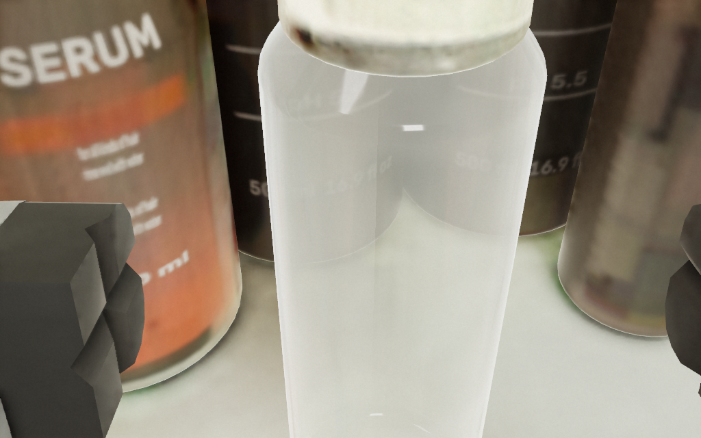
the surface at <167, 89> or the surface at <250, 86> nearer camera	The surface at <167, 89>.
the surface at <574, 127> camera range	20.1 cm.
3D dist the surface at <250, 86> to the surface at <633, 95>	8.6 cm.
camera-to-surface at <620, 70> distance	16.1 cm.
the surface at <633, 95> distance from lens	15.9 cm.
the surface at <138, 192> distance from lens	14.8 cm.
